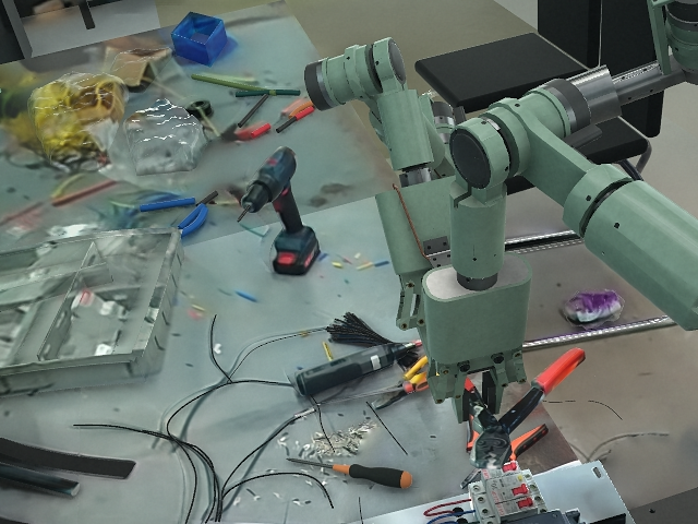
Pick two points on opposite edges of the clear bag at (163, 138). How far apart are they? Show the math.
Real size: about 19.3 cm
Endpoints: (128, 150), (203, 126)
Apparent size = sqrt((203 - 128)^2 + (150 - 126)^2) = 79 px
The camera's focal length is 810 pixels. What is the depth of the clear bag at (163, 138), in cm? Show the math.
Depth = focal length * real size / apparent size = 810 * 19.3 / 79 = 197.9 cm
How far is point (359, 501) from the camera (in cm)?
103.7
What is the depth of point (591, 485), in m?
1.02
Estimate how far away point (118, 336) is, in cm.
141.9
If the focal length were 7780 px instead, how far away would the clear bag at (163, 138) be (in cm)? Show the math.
Depth = focal length * real size / apparent size = 7780 * 19.3 / 79 = 1900.7 cm
